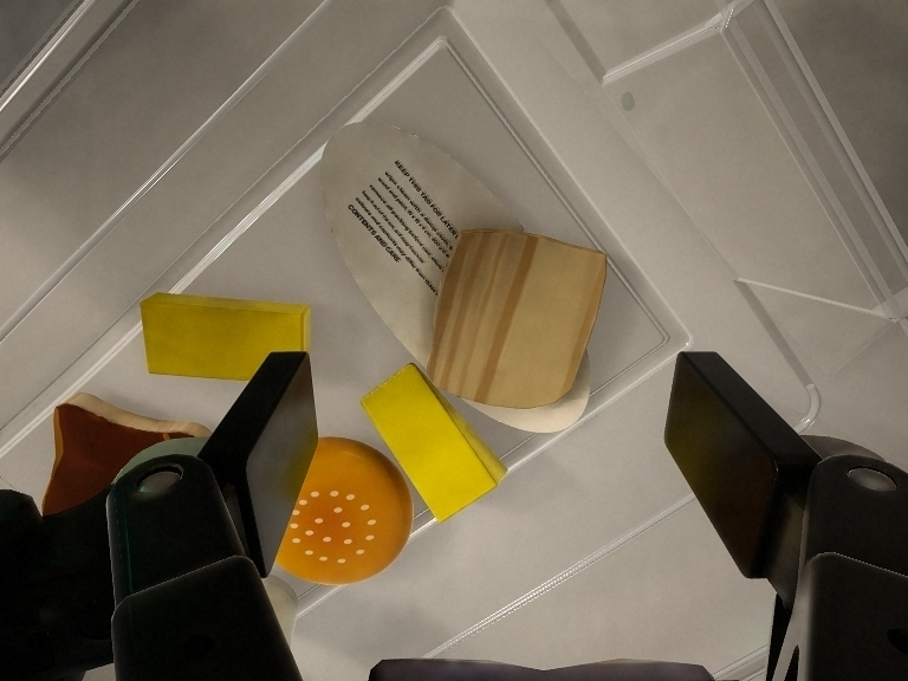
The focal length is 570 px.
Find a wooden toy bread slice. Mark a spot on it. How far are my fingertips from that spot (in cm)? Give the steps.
Where the fingertips would meet: pixel (487, 382), depth ≈ 12.2 cm
Wooden toy bread slice: pixel (485, 331), depth ≈ 21.6 cm
Forward = object depth - fingertip depth = 21.6 - 12.2 = 9.4 cm
Right of the fingertips ≈ 0.5 cm
Down from the fingertips ≈ -1.2 cm
Distance = sqrt(forward^2 + right^2 + down^2) = sqrt(9.4^2 + 0.5^2 + (-1.2)^2) = 9.5 cm
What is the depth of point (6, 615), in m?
0.062
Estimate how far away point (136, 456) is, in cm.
8.2
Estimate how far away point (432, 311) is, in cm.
22.2
